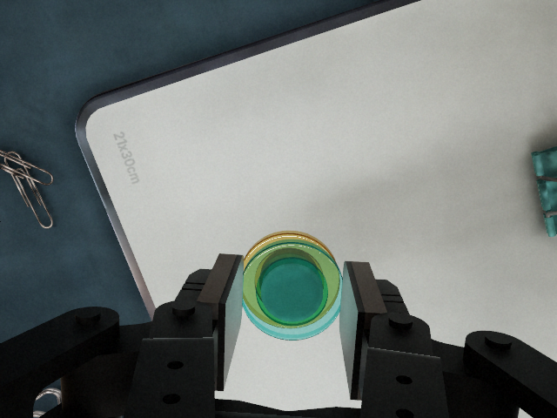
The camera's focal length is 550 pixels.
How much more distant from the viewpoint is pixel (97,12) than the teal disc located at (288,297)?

4.0 centimeters

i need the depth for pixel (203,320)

11.2 centimeters

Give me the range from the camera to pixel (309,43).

19.3 centimeters

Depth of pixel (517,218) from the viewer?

20.7 centimeters

